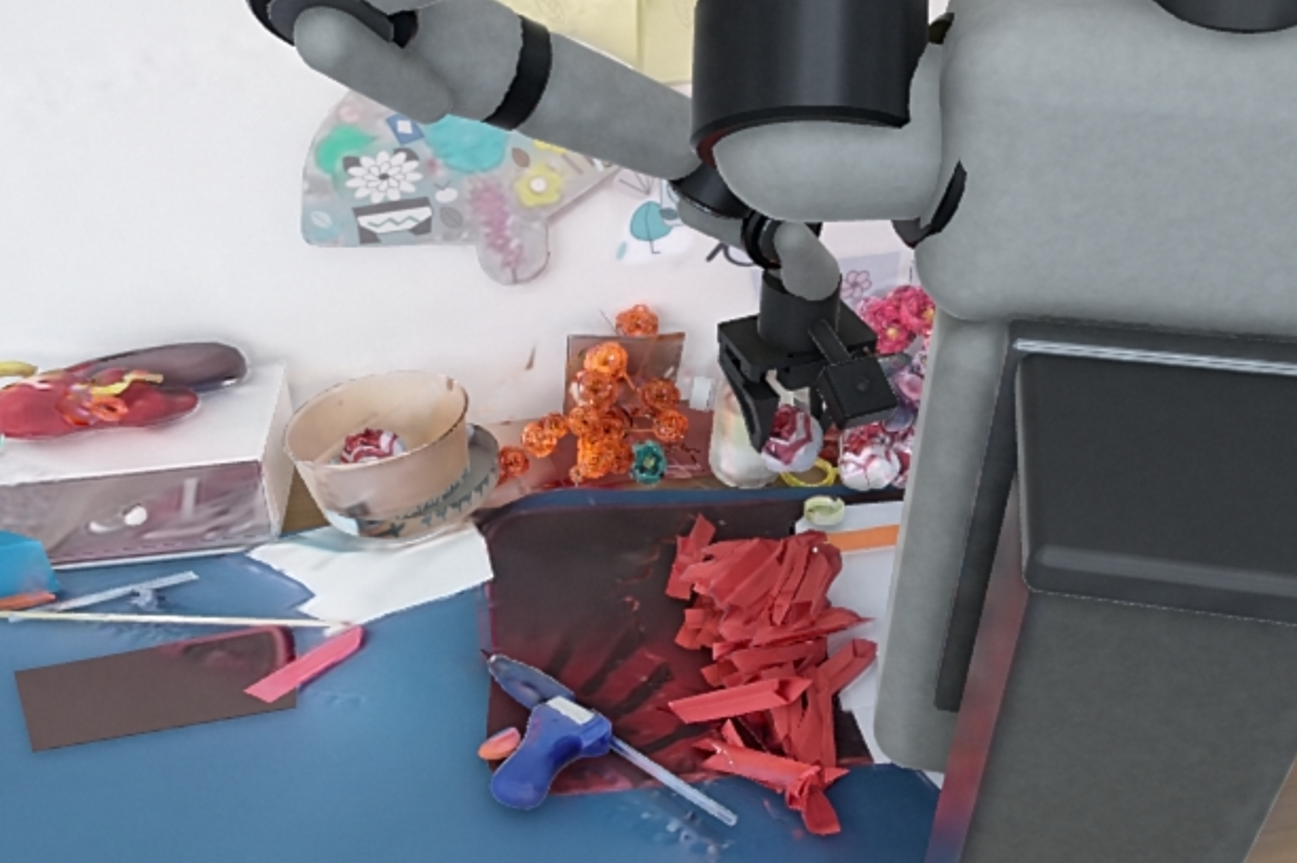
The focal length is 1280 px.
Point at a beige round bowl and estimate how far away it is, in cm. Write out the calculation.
Pixel: (400, 493)
Opposite edges: (284, 445), (467, 445)
Size in the image = 467 - 284 = 183 px
Real size ~ 15.6 cm
Depth = focal length * real size / size in the image = 1280 * 15.6 / 183 = 109.1 cm
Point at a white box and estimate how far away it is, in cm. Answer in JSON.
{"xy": [174, 498], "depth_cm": 108.5}
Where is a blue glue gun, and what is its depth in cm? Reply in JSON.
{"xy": [557, 737], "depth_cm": 88.1}
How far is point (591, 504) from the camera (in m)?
1.112
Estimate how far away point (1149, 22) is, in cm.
46.0
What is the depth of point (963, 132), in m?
0.490
